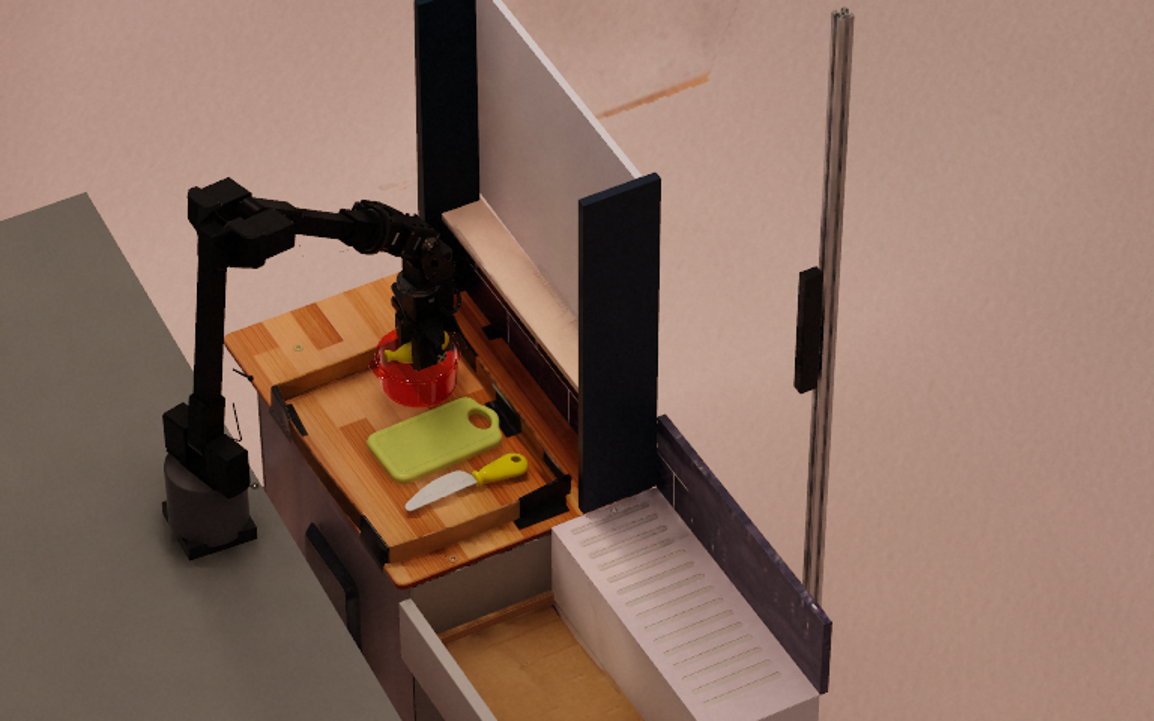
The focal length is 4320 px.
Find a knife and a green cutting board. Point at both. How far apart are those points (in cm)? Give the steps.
Knife: at (425, 496), depth ≈ 442.6 cm
Green cutting board: at (427, 455), depth ≈ 446.8 cm
Difference across the image ≈ 4.1 cm
Depth difference = 446.8 - 442.6 = 4.2 cm
Distance = √(difference across the image² + depth difference²) = √(4.1² + 4.2²) = 5.9 cm
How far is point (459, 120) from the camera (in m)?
4.486
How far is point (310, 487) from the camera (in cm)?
456.0
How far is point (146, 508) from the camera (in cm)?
441.2
